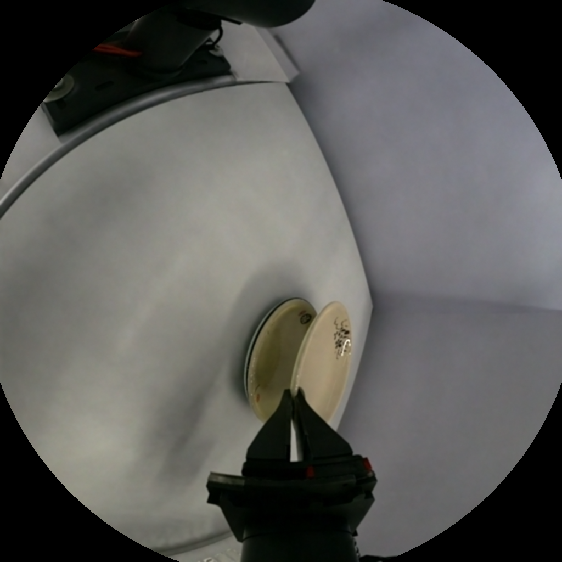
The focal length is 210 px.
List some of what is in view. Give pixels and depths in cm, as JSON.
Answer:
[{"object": "beige plate", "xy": [316, 381], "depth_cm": 20.2}]

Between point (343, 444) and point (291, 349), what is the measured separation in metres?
0.17

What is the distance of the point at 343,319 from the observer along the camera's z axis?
23.9 cm

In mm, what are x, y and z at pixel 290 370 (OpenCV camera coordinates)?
(12, 113, 243)

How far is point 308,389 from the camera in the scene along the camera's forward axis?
0.613ft

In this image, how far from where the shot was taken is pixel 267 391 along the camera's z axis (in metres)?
0.20

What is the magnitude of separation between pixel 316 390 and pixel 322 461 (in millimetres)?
141

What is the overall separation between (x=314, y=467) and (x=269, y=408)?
0.15 meters

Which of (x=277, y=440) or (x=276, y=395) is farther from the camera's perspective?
(x=276, y=395)

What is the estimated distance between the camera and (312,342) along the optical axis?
0.629 ft

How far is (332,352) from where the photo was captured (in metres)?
0.24

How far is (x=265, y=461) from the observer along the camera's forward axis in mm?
72

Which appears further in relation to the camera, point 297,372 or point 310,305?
point 310,305

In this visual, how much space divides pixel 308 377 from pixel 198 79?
33.0 centimetres

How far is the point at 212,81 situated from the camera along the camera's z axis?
5.50 inches

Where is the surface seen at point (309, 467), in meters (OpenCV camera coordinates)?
(0.013, 0.088, 0.068)

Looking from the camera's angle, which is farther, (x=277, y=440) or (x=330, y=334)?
(x=330, y=334)

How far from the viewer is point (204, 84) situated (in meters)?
0.13
